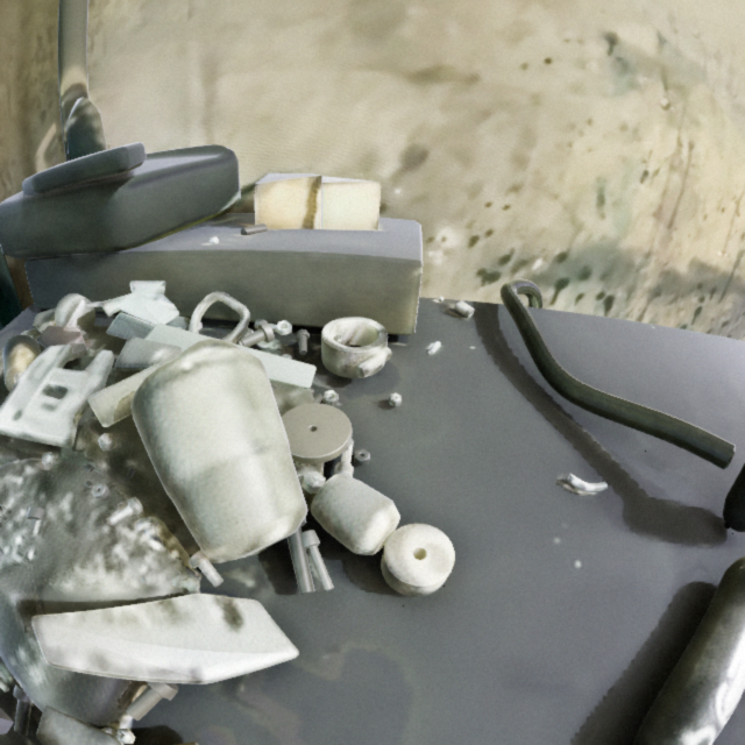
The Euclidean distance from the rectangular block at 281,193 to the flat round disc at 313,428 measures 13 centimeters.
The real-world distance between the white angular strip at 153,651 and the bent ring at 217,297 is approximately 12 centimeters.
The 3D distance between the large tapered cylinder at 232,504 and the ring clamp at 369,352 comes to 8 centimeters.
